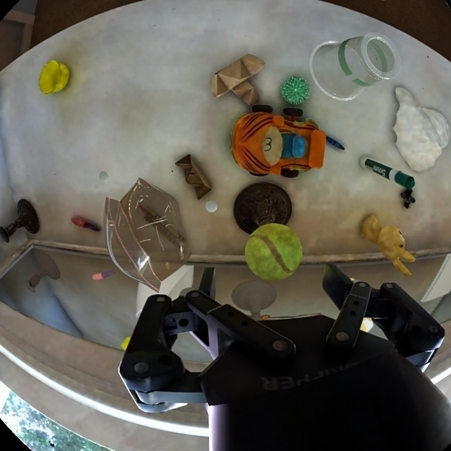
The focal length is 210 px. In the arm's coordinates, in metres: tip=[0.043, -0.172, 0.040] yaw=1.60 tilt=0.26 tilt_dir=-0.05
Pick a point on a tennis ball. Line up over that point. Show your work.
Tennis ball: pixel (267, 246)
Spot straight below the gripper: (263, 237)
Error right in the picture ~ 0.004 m
Error up in the picture ~ -0.003 m
Picture right, in the arm's axes = (cos(yaw), sin(yaw)) = (cos(1.60), sin(1.60)) = (-0.029, 1.000)
Picture up, in the arm's axes = (-sin(yaw), cos(yaw)) = (-1.000, -0.029)
Move = error right * picture right + error up * picture up = 0.004 * (-0.029, 1.000) + (-0.003) * (-1.000, -0.029) = (0.003, 0.004) m
Goal = tip + move = (0.043, -0.172) + (0.003, 0.004) = (0.046, -0.168) m
Distance to move = sqrt(0.003**2 + 0.004**2) = 0.005 m
Lined up to begin with (within 0.02 m)? 0.005 < 0.02, so yes
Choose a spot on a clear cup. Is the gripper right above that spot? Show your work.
Clear cup: pixel (341, 75)
Spot straight below the gripper: (263, 237)
Error right in the picture ~ 0.099 m
Error up in the picture ~ 0.181 m
Picture right, in the arm's axes = (cos(yaw), sin(yaw)) = (cos(1.60), sin(1.60)) = (-0.029, 1.000)
Picture up, in the arm's axes = (-sin(yaw), cos(yaw)) = (-1.000, -0.029)
Move = error right * picture right + error up * picture up = 0.099 * (-0.029, 1.000) + 0.181 * (-1.000, -0.029) = (-0.184, 0.094) m
Goal = tip + move = (0.043, -0.172) + (-0.184, 0.094) = (-0.141, -0.078) m
Distance to move = sqrt((-0.184)**2 + 0.094**2) = 0.207 m
Lined up (within 0.02 m)? 0.207 >= 0.02, so no
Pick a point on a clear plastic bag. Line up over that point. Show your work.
Clear plastic bag: pixel (163, 246)
Spot straight below the gripper: (263, 237)
Error right in the picture ~ -0.131 m
Error up in the picture ~ -0.053 m
Picture right, in the arm's axes = (cos(yaw), sin(yaw)) = (cos(1.60), sin(1.60)) = (-0.029, 1.000)
Picture up, in the arm's axes = (-sin(yaw), cos(yaw)) = (-1.000, -0.029)
Move = error right * picture right + error up * picture up = -0.131 * (-0.029, 1.000) + (-0.053) * (-1.000, -0.029) = (0.057, -0.129) m
Goal = tip + move = (0.043, -0.172) + (0.057, -0.129) = (0.100, -0.301) m
Distance to move = sqrt(0.057**2 + (-0.129)**2) = 0.141 m
Lined up to begin with (within 0.02 m)? 0.141 >= 0.02, so no
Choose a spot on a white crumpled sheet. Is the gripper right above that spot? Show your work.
White crumpled sheet: pixel (420, 130)
Spot straight below the gripper: (263, 237)
Error right in the picture ~ 0.247 m
Error up in the picture ~ 0.137 m
Picture right, in the arm's axes = (cos(yaw), sin(yaw)) = (cos(1.60), sin(1.60)) = (-0.029, 1.000)
Picture up, in the arm's axes = (-sin(yaw), cos(yaw)) = (-1.000, -0.029)
Move = error right * picture right + error up * picture up = 0.247 * (-0.029, 1.000) + 0.137 * (-1.000, -0.029) = (-0.144, 0.243) m
Goal = tip + move = (0.043, -0.172) + (-0.144, 0.243) = (-0.101, 0.071) m
Distance to move = sqrt((-0.144)**2 + 0.243**2) = 0.282 m
Lined up (within 0.02 m)? 0.282 >= 0.02, so no
